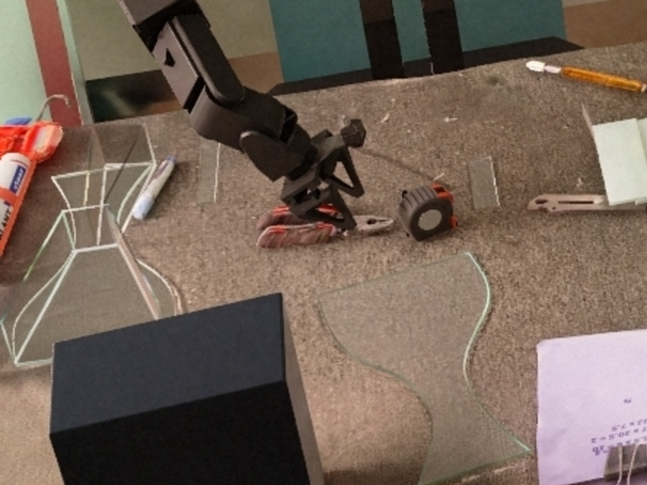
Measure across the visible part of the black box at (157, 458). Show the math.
True size ≈ 29.8 cm
Edge pixels: (62, 481), (313, 423)
Size in pixels = sqrt((313 - 62)^2 + (481 - 423)^2) = 258 px
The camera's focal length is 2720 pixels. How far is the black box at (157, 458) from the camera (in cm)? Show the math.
Distance from the camera = focal length * true size / size in pixels = 2720 * 29.8 / 258 = 314.2 cm
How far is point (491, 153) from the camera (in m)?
3.675
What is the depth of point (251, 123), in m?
3.447
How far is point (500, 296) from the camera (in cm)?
346.2
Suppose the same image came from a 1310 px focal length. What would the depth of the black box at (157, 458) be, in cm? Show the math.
Distance from the camera = focal length * true size / size in pixels = 1310 * 29.8 / 258 = 151.3 cm
